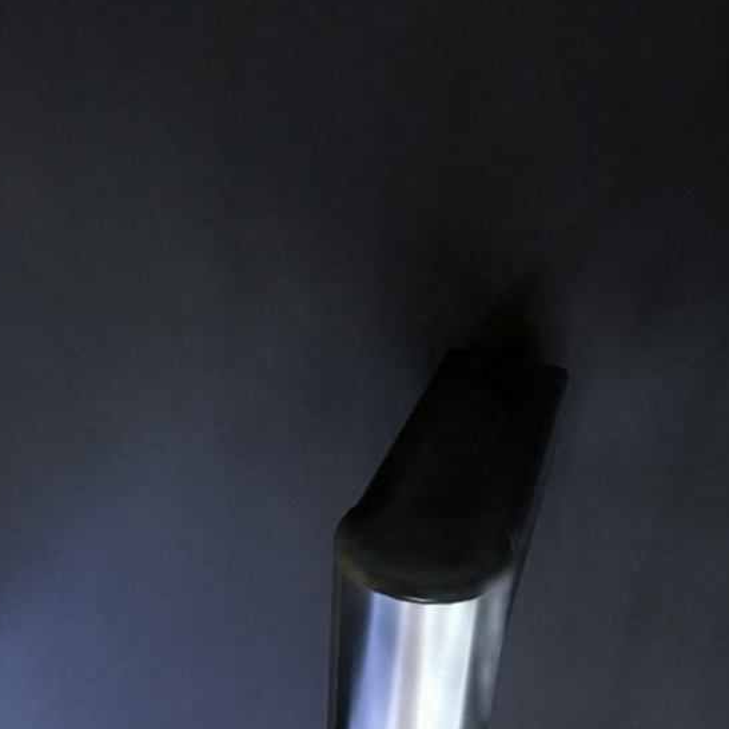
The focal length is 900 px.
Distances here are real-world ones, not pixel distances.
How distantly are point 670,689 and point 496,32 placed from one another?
75 millimetres

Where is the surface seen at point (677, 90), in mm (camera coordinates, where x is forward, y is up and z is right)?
(79, 23, 27)

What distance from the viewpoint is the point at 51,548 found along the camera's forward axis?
0.426ft

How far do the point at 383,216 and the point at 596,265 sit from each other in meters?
0.021

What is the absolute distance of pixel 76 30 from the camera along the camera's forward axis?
0.309 feet

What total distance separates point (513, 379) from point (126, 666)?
0.279 ft

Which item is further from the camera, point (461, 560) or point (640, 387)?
point (640, 387)

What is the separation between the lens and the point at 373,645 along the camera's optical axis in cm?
6.0

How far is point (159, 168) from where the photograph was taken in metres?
0.098

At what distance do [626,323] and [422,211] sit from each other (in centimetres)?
2.3

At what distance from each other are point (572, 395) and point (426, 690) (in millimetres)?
42

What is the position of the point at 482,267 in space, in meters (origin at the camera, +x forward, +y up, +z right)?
(0.091, 0.010, 0.012)

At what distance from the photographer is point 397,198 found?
0.091 m

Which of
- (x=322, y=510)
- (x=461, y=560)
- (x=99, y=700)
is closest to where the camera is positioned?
(x=461, y=560)

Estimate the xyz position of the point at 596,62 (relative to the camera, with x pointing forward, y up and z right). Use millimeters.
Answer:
(80, 26, 20)

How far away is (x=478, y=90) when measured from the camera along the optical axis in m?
0.084

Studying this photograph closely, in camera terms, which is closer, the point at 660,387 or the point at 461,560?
the point at 461,560

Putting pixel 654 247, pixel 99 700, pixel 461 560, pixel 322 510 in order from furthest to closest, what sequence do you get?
pixel 99 700
pixel 322 510
pixel 654 247
pixel 461 560

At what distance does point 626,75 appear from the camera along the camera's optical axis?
0.080m

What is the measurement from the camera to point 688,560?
9.7 centimetres

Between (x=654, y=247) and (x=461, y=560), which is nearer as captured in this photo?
(x=461, y=560)

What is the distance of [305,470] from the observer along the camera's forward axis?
109 mm

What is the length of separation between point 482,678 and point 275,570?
0.059 m
